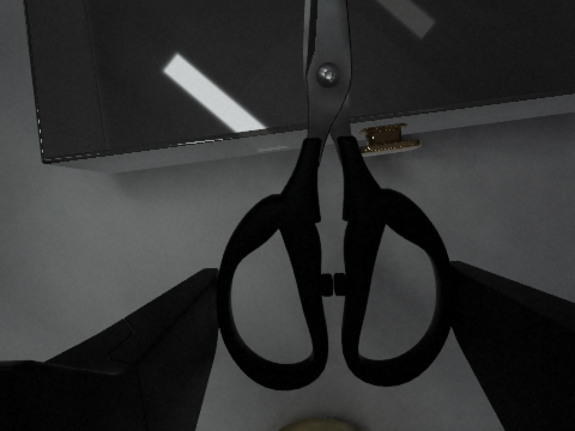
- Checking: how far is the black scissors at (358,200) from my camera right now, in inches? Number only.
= 4
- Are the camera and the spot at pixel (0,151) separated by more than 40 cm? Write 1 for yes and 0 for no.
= 0
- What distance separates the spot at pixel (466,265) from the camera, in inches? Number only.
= 4
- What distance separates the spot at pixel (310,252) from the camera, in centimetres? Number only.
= 10
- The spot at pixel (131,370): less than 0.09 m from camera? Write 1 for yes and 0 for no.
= 1
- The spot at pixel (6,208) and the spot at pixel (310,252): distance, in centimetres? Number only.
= 25
